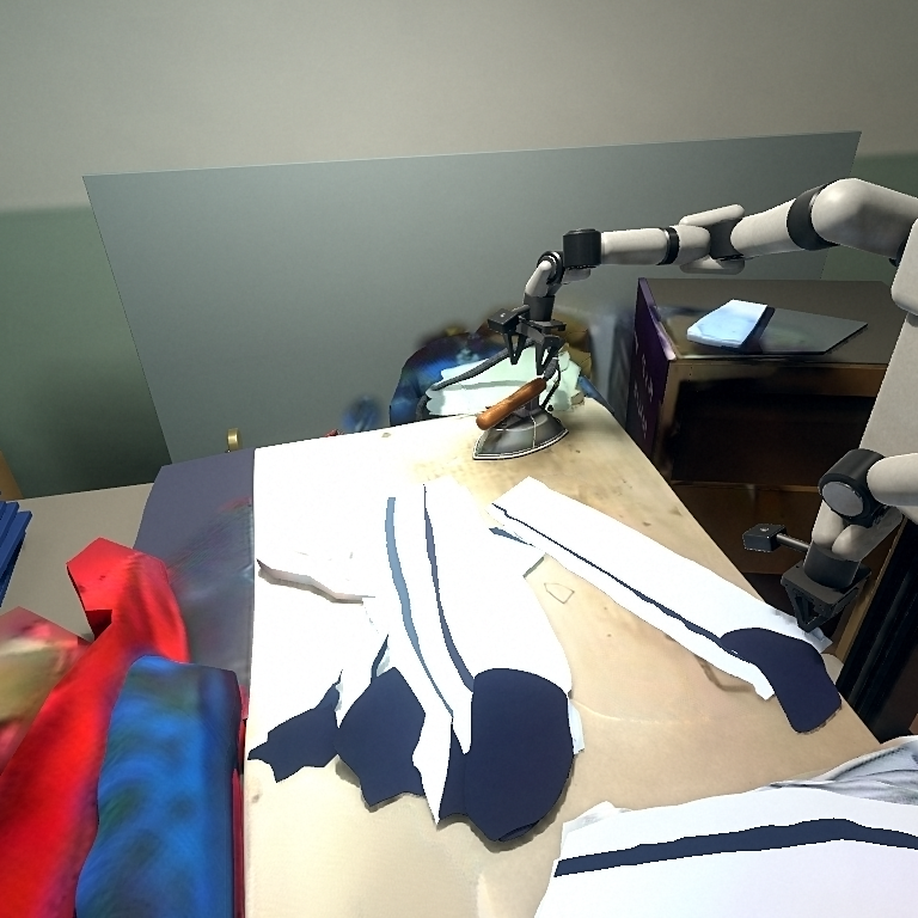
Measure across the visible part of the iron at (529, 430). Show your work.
True size: about 12.4 cm
Edge pixels: (507, 397), (542, 449)
Apparent size = sqrt((542 - 507)^2 + (449 - 397)^2) = 63 px
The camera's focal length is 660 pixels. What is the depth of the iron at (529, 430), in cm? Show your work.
Depth = focal length * true size / apparent size = 660 * 12.4 / 63 = 129.9 cm
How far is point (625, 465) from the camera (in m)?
1.240
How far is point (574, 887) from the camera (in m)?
0.601
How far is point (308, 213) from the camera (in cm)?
155.0
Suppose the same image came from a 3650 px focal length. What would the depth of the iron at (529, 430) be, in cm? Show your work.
Depth = focal length * true size / apparent size = 3650 * 12.4 / 63 = 718.4 cm
